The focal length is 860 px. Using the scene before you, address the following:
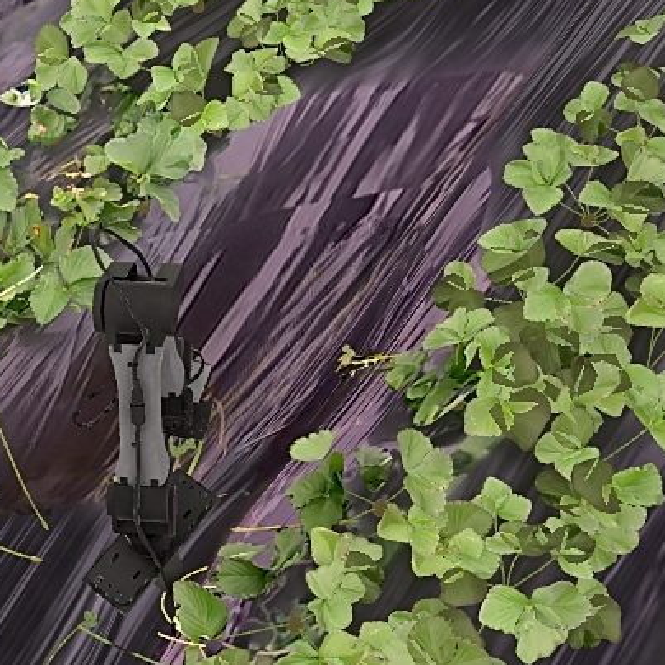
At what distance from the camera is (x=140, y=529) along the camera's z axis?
1074mm

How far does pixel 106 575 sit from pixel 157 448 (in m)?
0.23

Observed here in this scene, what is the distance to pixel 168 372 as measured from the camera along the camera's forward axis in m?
1.13

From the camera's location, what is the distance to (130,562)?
3.753 feet

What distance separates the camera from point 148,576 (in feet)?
3.73

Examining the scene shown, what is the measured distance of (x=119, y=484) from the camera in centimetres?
104.6

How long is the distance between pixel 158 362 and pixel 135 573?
0.34 meters

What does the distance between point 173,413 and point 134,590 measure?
24.8 centimetres

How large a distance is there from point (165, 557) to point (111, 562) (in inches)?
2.98

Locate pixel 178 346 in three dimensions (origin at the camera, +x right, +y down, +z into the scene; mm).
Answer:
(-232, 21, 1257)

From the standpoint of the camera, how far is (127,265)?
103.3 centimetres

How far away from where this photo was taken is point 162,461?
3.451ft

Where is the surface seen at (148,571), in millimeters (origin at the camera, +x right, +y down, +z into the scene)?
(-254, 329, 1139)

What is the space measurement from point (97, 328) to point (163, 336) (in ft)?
0.25

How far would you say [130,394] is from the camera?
0.99m

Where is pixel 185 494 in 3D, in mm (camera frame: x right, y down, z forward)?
(-213, 232, 1200)

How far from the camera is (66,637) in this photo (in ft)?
4.80
